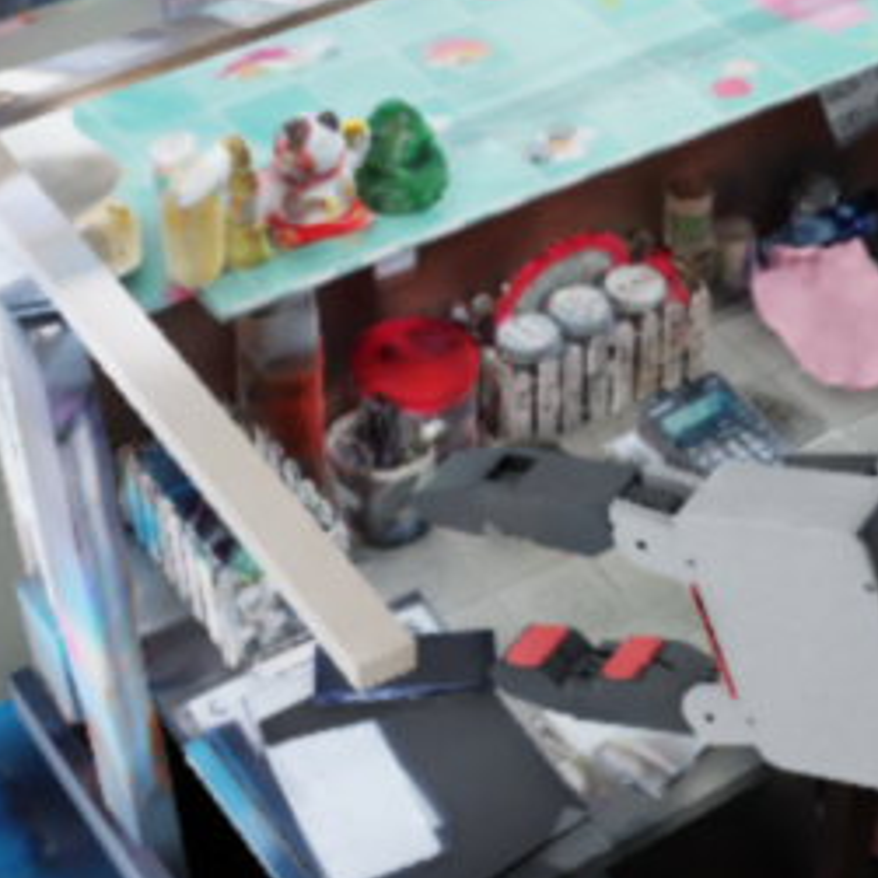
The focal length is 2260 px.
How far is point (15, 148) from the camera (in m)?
1.88
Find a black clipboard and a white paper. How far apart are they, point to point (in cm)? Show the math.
Black clipboard: at (494, 802), depth ≈ 186.2 cm
White paper: at (355, 795), depth ≈ 186.6 cm
Offset in the image plane ≈ 11.6 cm
Depth offset = 186.6 - 186.2 = 0.4 cm
Straight-line distance = sqrt(offset in the image plane^2 + depth offset^2) = sqrt(11.6^2 + 0.4^2) = 11.6 cm
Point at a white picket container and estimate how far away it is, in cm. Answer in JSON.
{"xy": [515, 404], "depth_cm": 212.8}
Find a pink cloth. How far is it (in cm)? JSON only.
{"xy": [841, 341], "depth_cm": 228.1}
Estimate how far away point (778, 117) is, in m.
2.33
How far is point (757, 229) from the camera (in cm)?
241.7
